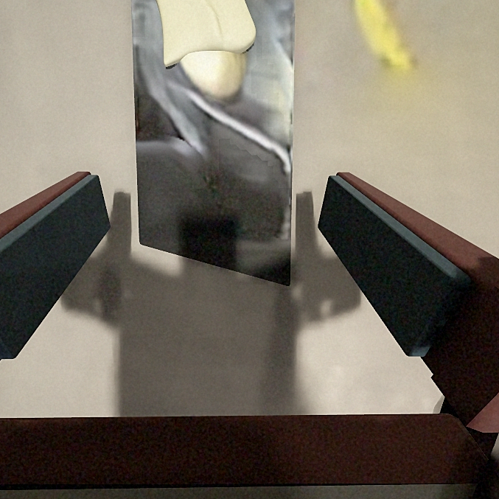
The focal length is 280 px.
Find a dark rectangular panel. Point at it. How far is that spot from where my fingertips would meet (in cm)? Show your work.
Where the fingertips would meet: at (214, 190), depth ~ 10.8 cm
Dark rectangular panel: at (201, 174), depth ~ 12.8 cm
Ahead = object depth - fingertip depth = 12.8 - 10.8 = 2.0 cm
Right of the fingertips ~ -0.7 cm
Down from the fingertips ~ -1.3 cm
Distance = sqrt(ahead**2 + right**2 + down**2) = sqrt(2.0**2 + (-0.7)**2 + (-1.3)**2) = 2.5 cm
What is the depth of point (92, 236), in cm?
8.7
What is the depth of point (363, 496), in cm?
2.0
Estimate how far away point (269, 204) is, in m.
0.13
